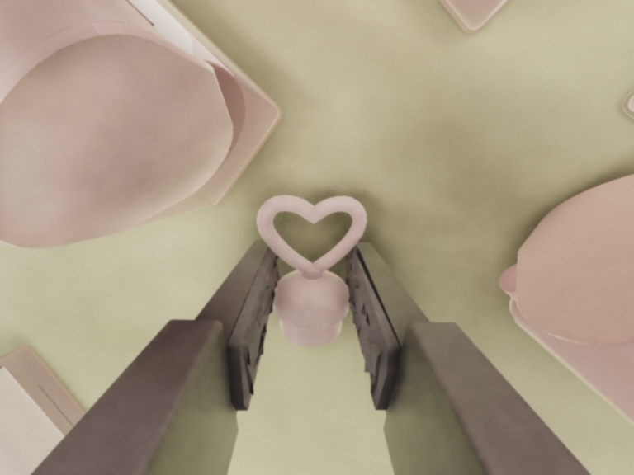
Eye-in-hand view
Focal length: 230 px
Input: From where the camera sits, does the pink heart cap at (305, 311) lie nearer than the spot at pixel (18, 140)? Yes or no?
Output: No.
Input: What distance is the spot at pixel (133, 372) from the camera at? Reply in plain English.
Output: Seen from the camera, the spot at pixel (133, 372) lies at a depth of 0.025 m.
Input: How far away does the spot at pixel (625, 341) sit from the point where this was shot? Reply in plain English.
Output: The spot at pixel (625, 341) is at a depth of 0.038 m.
